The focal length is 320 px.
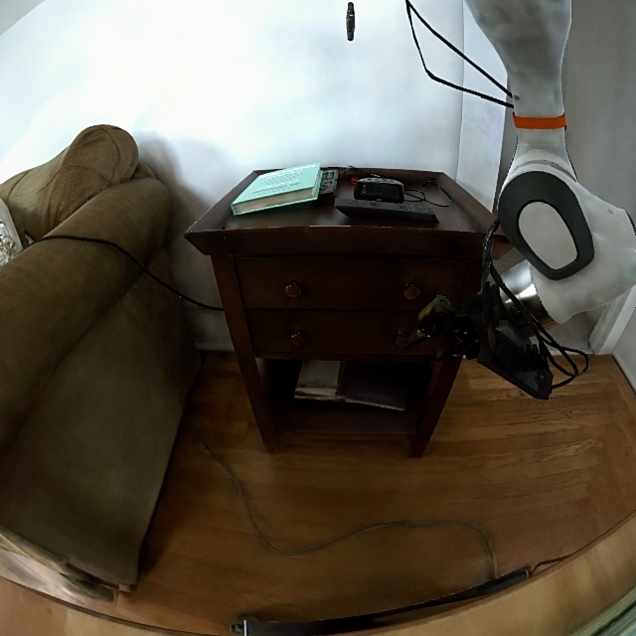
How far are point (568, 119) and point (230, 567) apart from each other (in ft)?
8.47

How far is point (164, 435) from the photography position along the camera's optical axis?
79.9cm

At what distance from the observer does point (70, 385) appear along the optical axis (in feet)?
1.49

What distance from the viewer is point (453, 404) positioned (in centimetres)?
98.8

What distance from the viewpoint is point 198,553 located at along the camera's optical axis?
2.071 feet

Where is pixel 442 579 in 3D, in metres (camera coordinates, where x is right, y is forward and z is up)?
(0.302, 0.555, -0.635)

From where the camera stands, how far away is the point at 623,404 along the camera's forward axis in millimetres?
859

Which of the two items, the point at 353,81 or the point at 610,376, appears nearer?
the point at 353,81

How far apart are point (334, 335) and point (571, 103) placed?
6.724ft

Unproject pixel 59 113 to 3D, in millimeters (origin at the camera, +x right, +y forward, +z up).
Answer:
(-869, 670, 685)

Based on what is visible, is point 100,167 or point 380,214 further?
point 100,167

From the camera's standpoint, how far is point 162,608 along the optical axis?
19.36 inches

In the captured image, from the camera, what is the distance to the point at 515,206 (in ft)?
0.80

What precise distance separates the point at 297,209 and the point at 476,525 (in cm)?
88.7

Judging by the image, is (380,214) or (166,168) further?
(166,168)

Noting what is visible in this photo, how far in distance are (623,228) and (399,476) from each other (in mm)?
810

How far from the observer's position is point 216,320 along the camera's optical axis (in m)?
1.14
